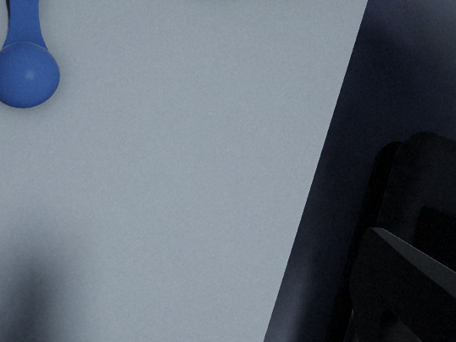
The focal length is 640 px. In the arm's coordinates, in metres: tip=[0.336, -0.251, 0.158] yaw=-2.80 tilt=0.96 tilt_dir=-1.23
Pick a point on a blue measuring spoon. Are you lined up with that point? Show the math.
Blue measuring spoon: at (23, 77)
Where the gripper would land if lowered vertically: (113, 332)
Error right in the image ~ -0.045 m
Error up in the image ~ 0.107 m
Image right, in the arm's axes = (cos(yaw), sin(yaw)) = (cos(-2.80), sin(-2.80)) = (-0.942, -0.335)
Image up, in the arm's axes = (-sin(yaw), cos(yaw)) = (0.335, -0.942)
Move = error right * image right + error up * image up = -0.045 * (-0.942, -0.335) + 0.107 * (0.335, -0.942) = (0.078, -0.086) m
New position = tip + move = (0.336, -0.251) + (0.078, -0.086) = (0.414, -0.337) m
Distance to move = sqrt(0.078**2 + (-0.086)**2) = 0.116 m
Lined up (within 0.02 m)? 0.116 >= 0.02, so no
